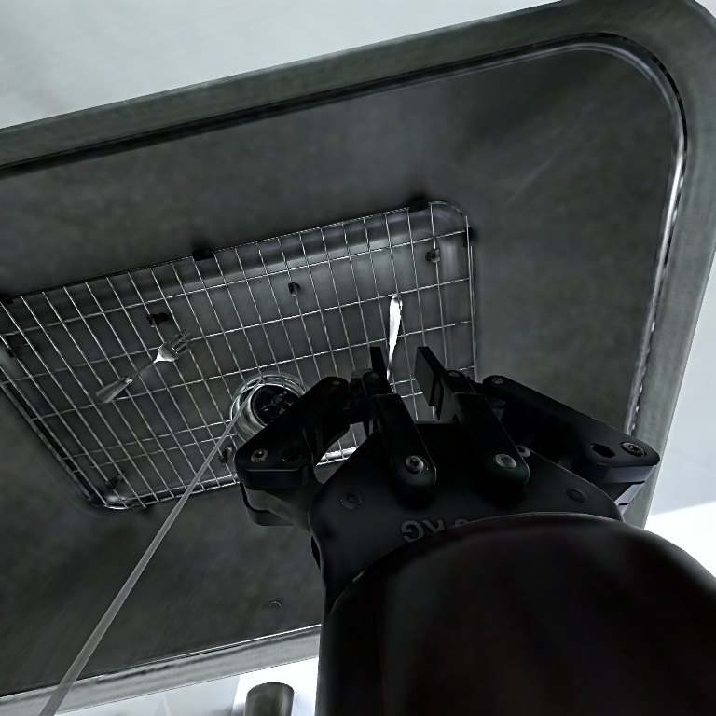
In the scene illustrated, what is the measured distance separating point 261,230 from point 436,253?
0.22 meters

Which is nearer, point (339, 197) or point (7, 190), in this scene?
point (7, 190)

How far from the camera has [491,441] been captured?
0.260ft

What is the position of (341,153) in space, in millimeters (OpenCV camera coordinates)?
(-11, -138, 174)

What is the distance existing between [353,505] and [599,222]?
25.7 centimetres

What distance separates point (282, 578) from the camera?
1.023 feet

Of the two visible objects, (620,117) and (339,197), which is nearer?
(620,117)

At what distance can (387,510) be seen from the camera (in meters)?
0.07

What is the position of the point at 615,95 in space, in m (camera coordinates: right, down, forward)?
(0.145, -0.148, 0.146)

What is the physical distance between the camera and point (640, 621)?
28mm

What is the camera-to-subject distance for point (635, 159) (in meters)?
0.16

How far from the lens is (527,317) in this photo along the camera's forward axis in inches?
11.06

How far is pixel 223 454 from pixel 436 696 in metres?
0.47

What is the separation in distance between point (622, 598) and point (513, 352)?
13.00 inches

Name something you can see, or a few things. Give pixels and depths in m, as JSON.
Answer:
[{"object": "sink bottom grid", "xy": [98, 499], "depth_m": 0.433}, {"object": "small steel fork", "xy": [164, 349], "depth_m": 0.350}]

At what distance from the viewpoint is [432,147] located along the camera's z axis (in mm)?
195

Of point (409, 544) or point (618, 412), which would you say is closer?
point (409, 544)

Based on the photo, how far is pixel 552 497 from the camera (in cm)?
7.0
